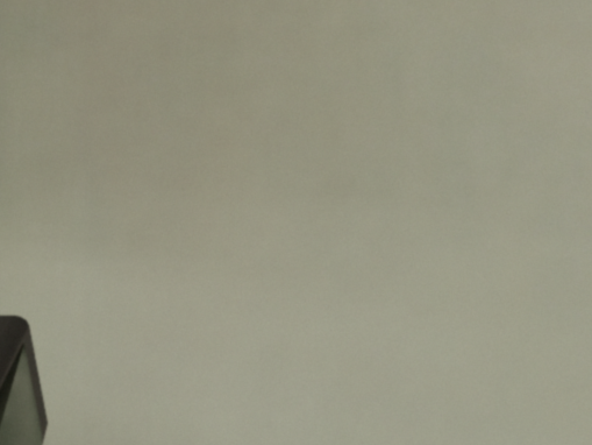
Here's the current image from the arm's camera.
Operator: Please report the distance between the lens and the surface at (413, 83). Roughly is fine. Say it as you would aloud.
Robot: Thirty-four centimetres.
Operator: Which is at less depth: the surface at (366, 320) or the surface at (22, 345)?
Robot: The surface at (22, 345).
Operator: Is the separation between the surface at (266, 435) and the camera under 10 centimetres?
Robot: No.
Operator: Determine the distance from the surface at (413, 83) to the surface at (435, 254). Roughly is fine. Say it as you would aloud.
Robot: Five centimetres.
Operator: How far away from the viewer does the surface at (435, 254) sit? Roughly is fine. Say it as you would aloud.
Robot: Thirty-two centimetres.
